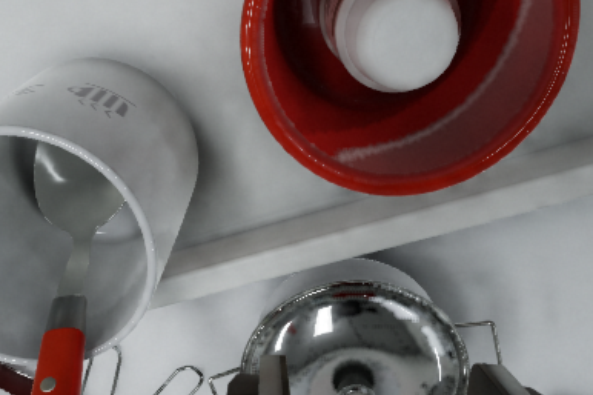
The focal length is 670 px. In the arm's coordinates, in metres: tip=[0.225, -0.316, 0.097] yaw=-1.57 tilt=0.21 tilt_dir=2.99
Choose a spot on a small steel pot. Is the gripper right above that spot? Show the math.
Small steel pot: at (355, 266)
Going straight down, the gripper lands at: (337, 193)
Offset right in the picture ≈ 0.011 m
Offset up in the picture ≈ -0.031 m
Picture right, in the arm's axes = (cos(yaw), sin(yaw)) = (cos(-1.57), sin(-1.57)) = (0.001, -1.000)
Picture up, in the arm's axes = (-sin(yaw), cos(yaw)) = (1.000, 0.001)
Move = offset right · picture right + offset up · picture up = 0.011 · (0.001, -1.000) + (-0.031) · (1.000, 0.001) = (-0.031, -0.011) m
Goal = tip + move = (0.225, -0.316) + (-0.031, -0.011) = (0.194, -0.327) m
Length of the move = √((-0.031)² + (-0.011)²) = 0.033 m
Lined up (within 0.02 m)? 0.033 ≥ 0.02, so no
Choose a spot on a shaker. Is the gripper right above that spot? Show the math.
Shaker: at (420, 26)
Going straight down, the gripper lands at: (337, 193)
Offset right in the picture ≈ 0.011 m
Offset up in the picture ≈ 0.078 m
Picture right, in the arm's axes = (cos(yaw), sin(yaw)) = (cos(-1.57), sin(-1.57)) = (0.001, -1.000)
Picture up, in the arm's axes = (-sin(yaw), cos(yaw)) = (1.000, 0.001)
Move = offset right · picture right + offset up · picture up = 0.011 · (0.001, -1.000) + 0.078 · (1.000, 0.001) = (0.078, -0.011) m
Goal = tip + move = (0.225, -0.316) + (0.078, -0.011) = (0.303, -0.327) m
Length of the move = √(0.078² + (-0.011)²) = 0.079 m
Lined up (within 0.02 m)? 0.079 ≥ 0.02, so no
